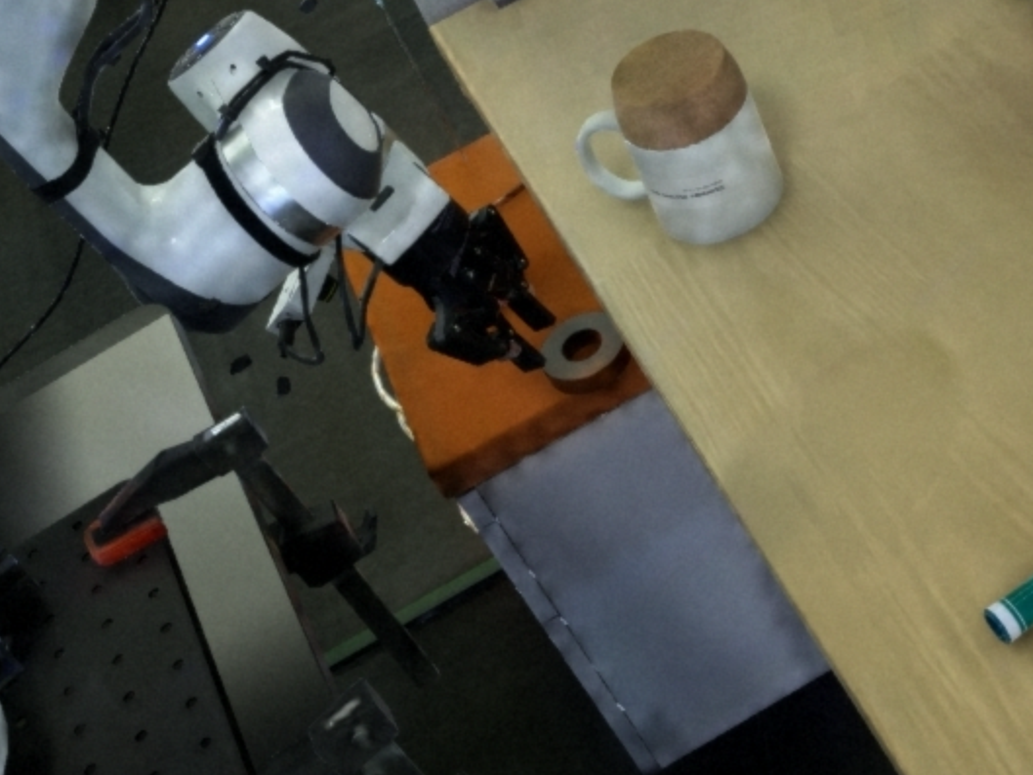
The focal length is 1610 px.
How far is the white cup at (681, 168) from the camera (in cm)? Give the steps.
True size ≈ 13.6 cm
Edge pixels: (634, 47), (710, 243)
Size in the image = √((710 − 634)² + (243 − 47)²) = 210 px
Distance = focal length × true size ÷ size in the image = 1610 × 13.6 ÷ 210 = 104.3 cm
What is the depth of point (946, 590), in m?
0.811
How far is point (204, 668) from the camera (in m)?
0.737
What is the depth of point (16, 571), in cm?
78.9
